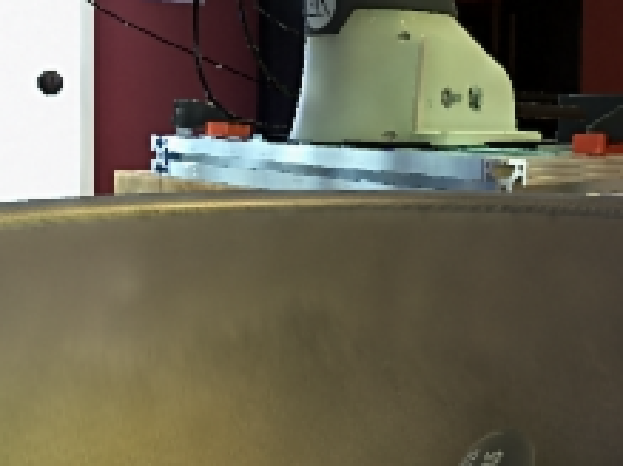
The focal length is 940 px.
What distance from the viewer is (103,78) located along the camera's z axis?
2371 mm

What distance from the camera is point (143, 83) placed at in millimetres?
2424

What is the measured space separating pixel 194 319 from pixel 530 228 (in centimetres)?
6.4

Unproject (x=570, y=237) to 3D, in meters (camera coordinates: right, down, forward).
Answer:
(0.050, 0.001, 0.175)

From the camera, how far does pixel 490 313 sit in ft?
0.587

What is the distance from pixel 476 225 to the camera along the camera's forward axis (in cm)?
18.0

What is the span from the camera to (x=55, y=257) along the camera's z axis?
162 mm

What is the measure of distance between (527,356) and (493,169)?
400 millimetres

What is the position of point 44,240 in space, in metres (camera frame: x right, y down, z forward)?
(-0.042, 0.001, 0.160)

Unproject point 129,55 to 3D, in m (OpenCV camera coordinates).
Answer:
(-0.441, -0.445, 2.396)

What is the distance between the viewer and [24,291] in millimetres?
159

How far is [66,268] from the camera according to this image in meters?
0.163

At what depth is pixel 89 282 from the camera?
16.5 centimetres

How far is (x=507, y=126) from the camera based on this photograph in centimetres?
80.7
